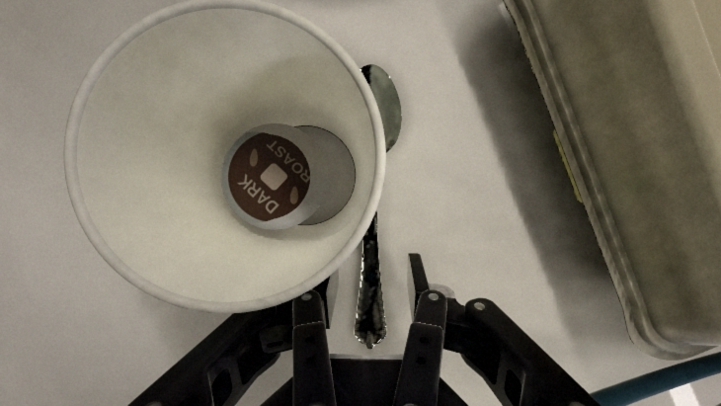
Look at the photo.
claw tip to pixel x=109, y=10 distance: 0.229 m.
jaw alignment to pixel x=5, y=90: 0.231 m to the left; 0.097 m up.
pixel x=5, y=90 depth along approach from the gripper tips: 0.049 m.
tool-frame planar TCP move to pixel x=314, y=130: 0.035 m to the left; 0.074 m up.
